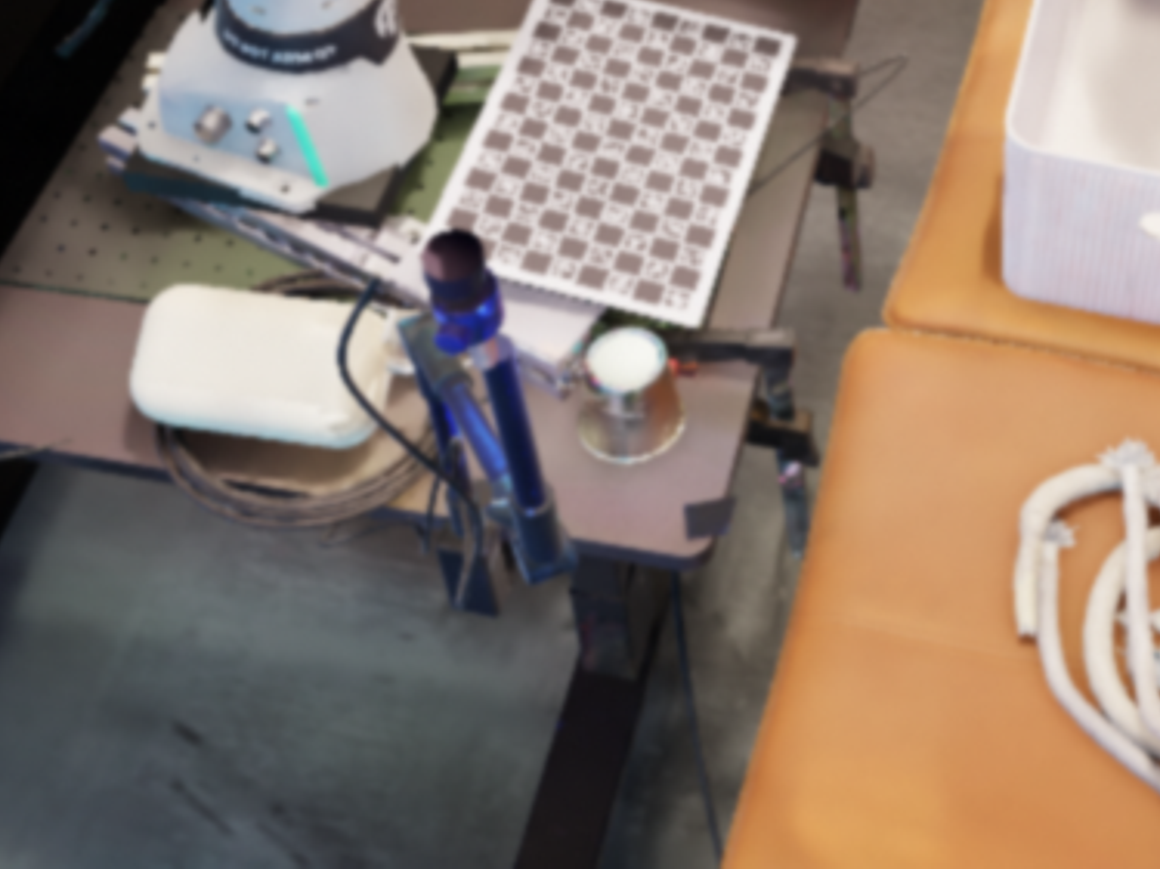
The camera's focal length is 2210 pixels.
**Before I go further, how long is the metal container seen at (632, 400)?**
It measures roughly 0.09 m.

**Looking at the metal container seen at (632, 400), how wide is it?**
My estimate is 0.06 m.

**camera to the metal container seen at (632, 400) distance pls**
Its depth is about 1.44 m.

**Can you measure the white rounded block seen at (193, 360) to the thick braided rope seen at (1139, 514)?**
Straight line: 0.62 m.

